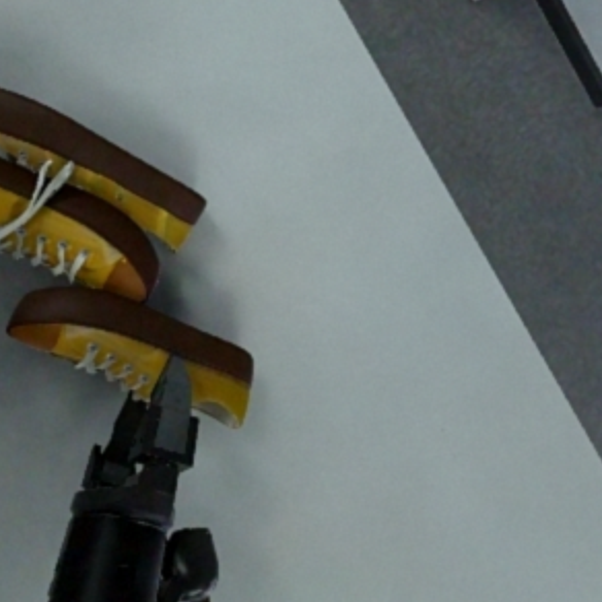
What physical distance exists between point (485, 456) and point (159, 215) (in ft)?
1.758

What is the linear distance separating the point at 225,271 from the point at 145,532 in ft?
0.764

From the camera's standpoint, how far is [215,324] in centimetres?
48.0

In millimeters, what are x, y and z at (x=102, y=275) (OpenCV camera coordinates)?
(-176, -29, 351)

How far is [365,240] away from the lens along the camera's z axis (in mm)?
535

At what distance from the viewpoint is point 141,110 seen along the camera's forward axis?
0.385 metres

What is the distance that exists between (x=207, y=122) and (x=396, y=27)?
1220 mm

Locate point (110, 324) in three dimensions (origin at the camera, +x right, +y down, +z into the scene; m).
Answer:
(-0.165, 0.012, 0.354)

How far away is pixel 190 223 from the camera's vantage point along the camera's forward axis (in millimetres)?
389

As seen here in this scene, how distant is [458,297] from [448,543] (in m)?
0.300

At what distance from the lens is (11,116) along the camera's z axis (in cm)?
27.2

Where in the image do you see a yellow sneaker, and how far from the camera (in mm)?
(135,361), 377 mm

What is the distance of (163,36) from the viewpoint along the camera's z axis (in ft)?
1.222

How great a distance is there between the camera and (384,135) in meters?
0.513

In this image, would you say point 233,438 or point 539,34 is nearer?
point 233,438

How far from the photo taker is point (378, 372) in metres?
0.583

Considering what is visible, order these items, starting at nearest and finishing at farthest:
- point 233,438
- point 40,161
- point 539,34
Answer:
point 40,161
point 233,438
point 539,34
